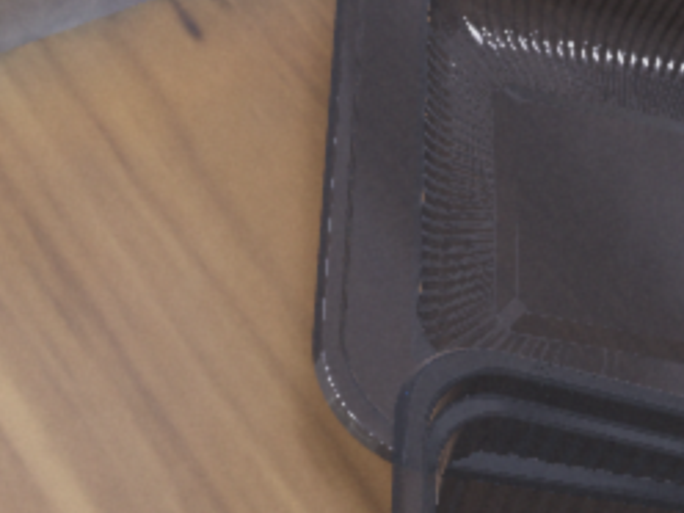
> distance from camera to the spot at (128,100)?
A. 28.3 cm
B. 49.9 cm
A.
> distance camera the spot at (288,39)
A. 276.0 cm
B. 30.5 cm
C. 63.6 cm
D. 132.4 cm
B.
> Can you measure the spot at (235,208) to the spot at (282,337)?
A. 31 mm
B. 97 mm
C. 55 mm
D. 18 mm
A.
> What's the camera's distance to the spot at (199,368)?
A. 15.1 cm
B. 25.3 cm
B.
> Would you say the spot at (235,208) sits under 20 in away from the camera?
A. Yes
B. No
A.
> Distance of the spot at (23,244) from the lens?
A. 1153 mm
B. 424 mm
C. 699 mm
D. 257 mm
D.
